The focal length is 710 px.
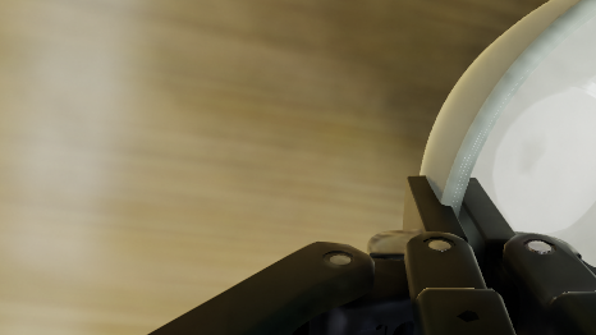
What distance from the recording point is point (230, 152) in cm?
22.2

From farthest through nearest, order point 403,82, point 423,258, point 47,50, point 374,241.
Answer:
point 403,82
point 47,50
point 374,241
point 423,258

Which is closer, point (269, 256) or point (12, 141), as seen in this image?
point (12, 141)

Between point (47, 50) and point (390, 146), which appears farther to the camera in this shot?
point (390, 146)

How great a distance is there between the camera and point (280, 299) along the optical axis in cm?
10.6

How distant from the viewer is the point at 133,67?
20.7 centimetres

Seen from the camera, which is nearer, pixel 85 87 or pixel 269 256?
pixel 85 87

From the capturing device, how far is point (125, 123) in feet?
0.695

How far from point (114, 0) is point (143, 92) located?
2.8 cm

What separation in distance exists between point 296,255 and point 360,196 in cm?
11.9

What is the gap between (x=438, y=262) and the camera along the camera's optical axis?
11.8 cm

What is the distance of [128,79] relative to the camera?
0.681 ft

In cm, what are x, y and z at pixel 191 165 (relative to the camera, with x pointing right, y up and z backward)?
(-3.3, 0.1, -22.1)

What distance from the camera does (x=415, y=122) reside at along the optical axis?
0.765 ft

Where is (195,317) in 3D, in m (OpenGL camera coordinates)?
(-0.015, -0.021, -0.102)

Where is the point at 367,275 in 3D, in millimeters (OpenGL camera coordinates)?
(11, -18, -117)

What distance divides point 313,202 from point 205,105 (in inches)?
1.94

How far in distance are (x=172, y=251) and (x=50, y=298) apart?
4.0 centimetres

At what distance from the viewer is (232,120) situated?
219 mm

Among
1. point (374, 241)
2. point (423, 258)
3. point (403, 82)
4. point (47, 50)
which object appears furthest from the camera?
point (403, 82)

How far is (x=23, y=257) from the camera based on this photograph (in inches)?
8.60

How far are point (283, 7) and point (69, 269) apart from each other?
105 mm

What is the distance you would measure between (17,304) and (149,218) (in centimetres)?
4.9
